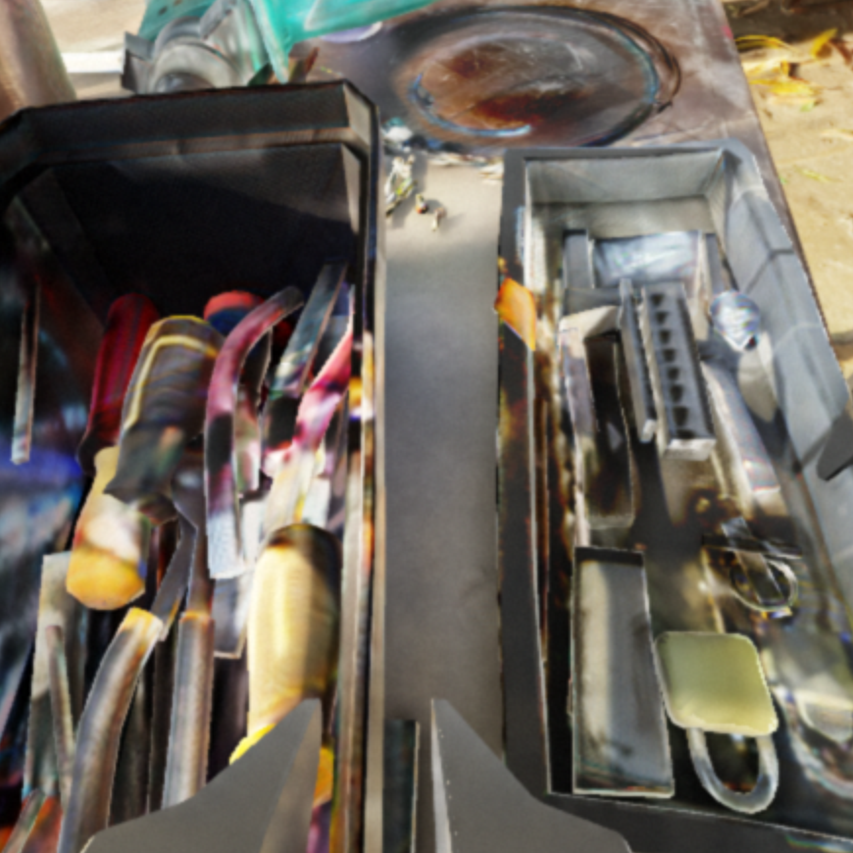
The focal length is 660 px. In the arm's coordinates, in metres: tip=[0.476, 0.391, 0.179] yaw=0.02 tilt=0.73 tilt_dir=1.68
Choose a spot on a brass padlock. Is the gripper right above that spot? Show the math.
Brass padlock: at (697, 669)
Where the gripper would land: (426, 823)
Error right in the picture ≈ 0.080 m
Error up in the picture ≈ 0.036 m
Picture right, in the arm's axes = (cos(yaw), sin(yaw)) = (cos(0.02), sin(0.02)) = (1.000, 0.020)
Picture up, in the arm's axes = (-sin(yaw), cos(yaw)) = (-0.020, 1.000)
Move = error right × picture right + error up × picture up = 0.080 × (1.000, 0.020) + 0.036 × (-0.020, 1.000) = (0.079, 0.038) m
Goal = tip + move = (0.476, 0.391) + (0.079, 0.038) = (0.555, 0.429) m
Distance to move = √(0.079² + 0.038²) = 0.088 m
Lined up (within 0.02 m)? 0.088 ≥ 0.02, so no
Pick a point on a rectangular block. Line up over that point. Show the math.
Rectangular block: at (608, 652)
Where the gripper would land: (426, 823)
Error right in the picture ≈ 0.057 m
Error up in the picture ≈ 0.043 m
Picture right, in the arm's axes = (cos(yaw), sin(yaw)) = (cos(0.02), sin(0.02)) = (1.000, 0.020)
Picture up, in the arm's axes = (-sin(yaw), cos(yaw)) = (-0.020, 1.000)
Move = error right × picture right + error up × picture up = 0.057 × (1.000, 0.020) + 0.043 × (-0.020, 1.000) = (0.056, 0.044) m
Goal = tip + move = (0.476, 0.391) + (0.056, 0.044) = (0.532, 0.435) m
Distance to move = √(0.056² + 0.044²) = 0.071 m
Lined up before the move (within 0.02 m)? 0.071 ≥ 0.02, so no
